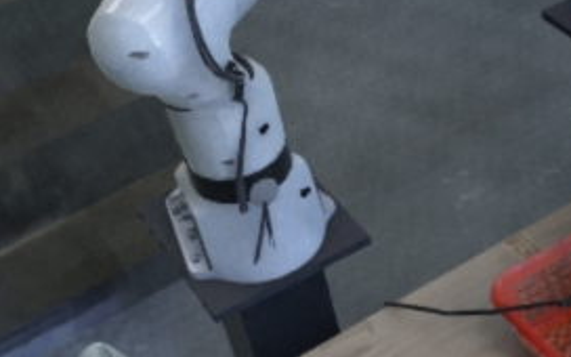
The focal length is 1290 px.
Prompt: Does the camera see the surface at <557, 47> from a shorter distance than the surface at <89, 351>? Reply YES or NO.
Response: NO

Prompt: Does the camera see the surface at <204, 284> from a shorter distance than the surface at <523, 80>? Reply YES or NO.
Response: YES

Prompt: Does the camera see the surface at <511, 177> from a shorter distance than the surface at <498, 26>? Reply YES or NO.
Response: YES

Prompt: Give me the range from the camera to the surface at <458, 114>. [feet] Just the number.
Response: 9.2

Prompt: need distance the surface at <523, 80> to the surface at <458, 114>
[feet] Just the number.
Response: 0.6

